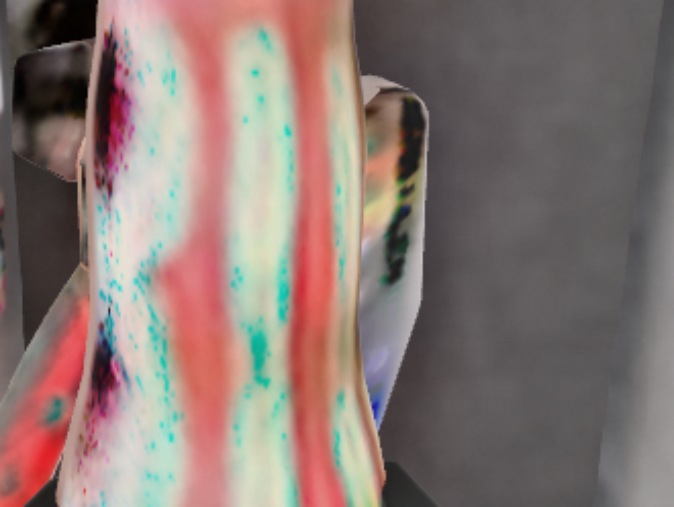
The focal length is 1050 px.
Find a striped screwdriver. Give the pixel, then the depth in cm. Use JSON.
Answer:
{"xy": [225, 137], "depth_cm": 8.3}

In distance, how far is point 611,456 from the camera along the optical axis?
0.630 ft

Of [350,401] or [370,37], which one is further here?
[370,37]

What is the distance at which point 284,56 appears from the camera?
0.277 feet

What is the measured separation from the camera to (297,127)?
0.09m

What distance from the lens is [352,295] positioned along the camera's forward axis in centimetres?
9.6

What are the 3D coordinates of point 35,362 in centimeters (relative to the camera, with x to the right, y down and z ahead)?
(-4.1, 1.5, 14.0)

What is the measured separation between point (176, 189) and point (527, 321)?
9.8cm

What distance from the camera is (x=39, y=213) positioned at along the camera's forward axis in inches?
6.67

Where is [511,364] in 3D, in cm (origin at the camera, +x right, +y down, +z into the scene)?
(2.8, 1.8, 17.5)

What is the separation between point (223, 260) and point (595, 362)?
0.343ft

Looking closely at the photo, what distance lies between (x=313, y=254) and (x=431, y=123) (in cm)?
7.8

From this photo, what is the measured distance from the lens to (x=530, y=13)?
155mm

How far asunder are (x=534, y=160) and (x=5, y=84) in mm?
88

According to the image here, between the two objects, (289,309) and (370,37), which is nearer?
(289,309)

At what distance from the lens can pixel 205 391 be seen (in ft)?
0.29

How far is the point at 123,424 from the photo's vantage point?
0.304 feet
